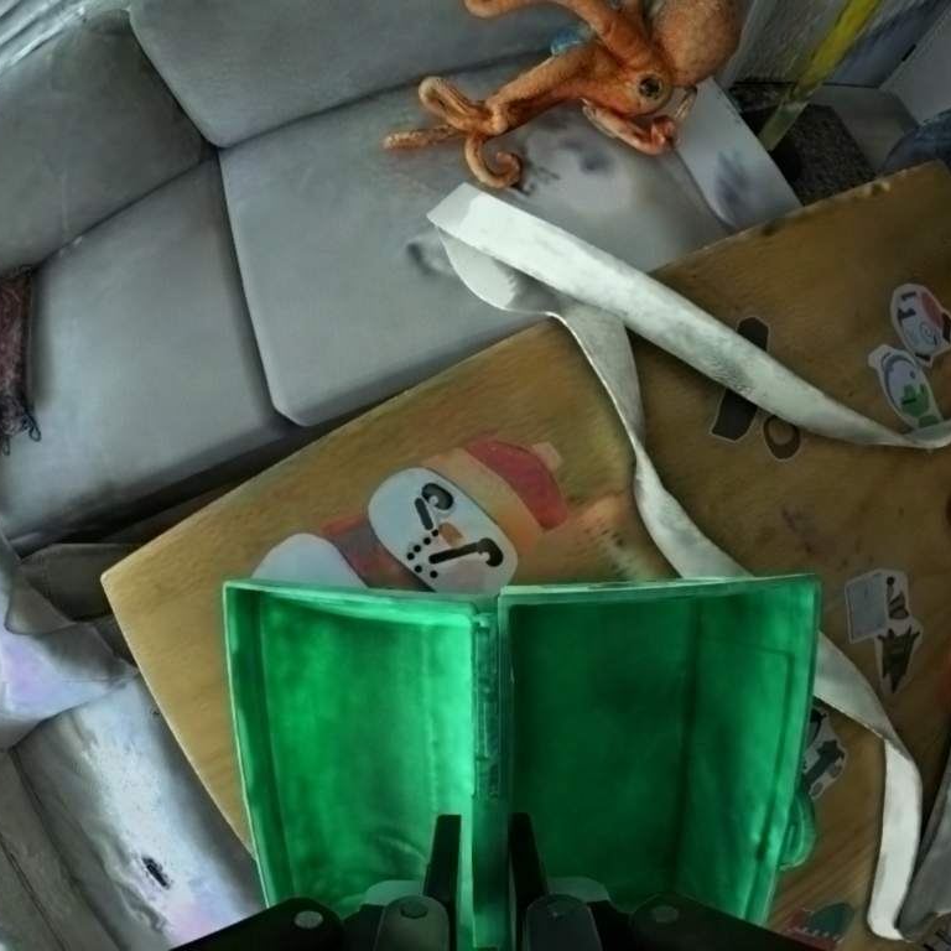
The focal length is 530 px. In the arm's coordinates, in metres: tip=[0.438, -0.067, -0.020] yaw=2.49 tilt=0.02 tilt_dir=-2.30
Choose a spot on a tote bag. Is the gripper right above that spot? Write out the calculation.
Tote bag: at (576, 274)
Where the gripper would land: (483, 821)
Gap right in the image ≈ 0.038 m
Gap up in the image ≈ 0.186 m
Image right, in the arm's axes = (cos(yaw), sin(yaw)) = (cos(2.49), sin(2.49)) = (-0.795, 0.606)
Image up, in the arm's axes = (-sin(yaw), cos(yaw)) = (-0.606, -0.795)
Move = gap right × image right + gap up × image up = 0.038 × (-0.795, 0.606) + 0.186 × (-0.606, -0.795) = (-0.143, -0.125) m
New position = tip + move = (0.438, -0.067) + (-0.143, -0.125) = (0.295, -0.192) m
Distance to move = √((-0.143)² + (-0.125)²) = 0.190 m
Lined up (within 0.02 m)? 0.190 ≥ 0.02, so no
